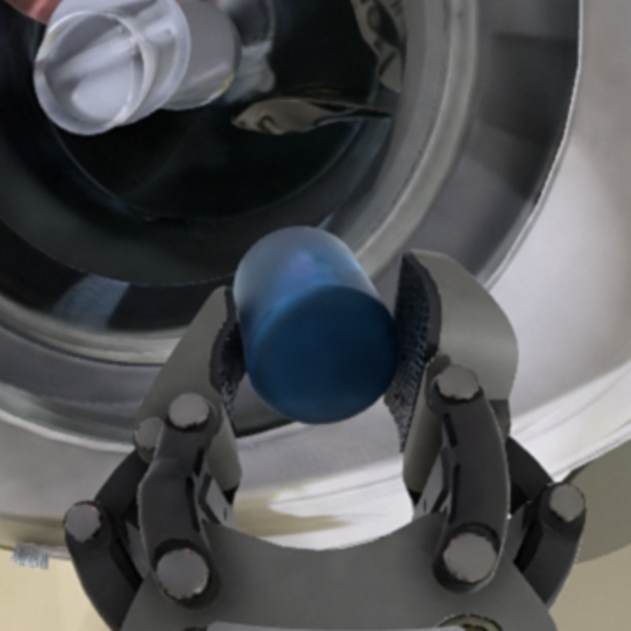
the blue cap seen at (314, 332)/the beige printed cloth seen at (375, 21) closer to camera ... The blue cap.
the blue cap seen at (314, 332) grasp width ... 37mm.
